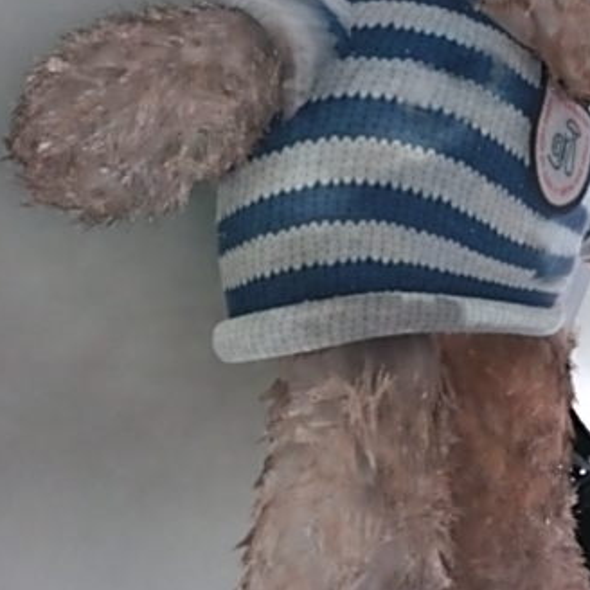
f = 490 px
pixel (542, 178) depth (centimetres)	9.5
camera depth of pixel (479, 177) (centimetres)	9.0
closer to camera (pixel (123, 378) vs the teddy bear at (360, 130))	teddy bear at (360, 130)
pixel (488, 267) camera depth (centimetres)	10.0
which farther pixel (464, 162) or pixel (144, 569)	pixel (144, 569)
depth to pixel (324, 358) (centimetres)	11.3
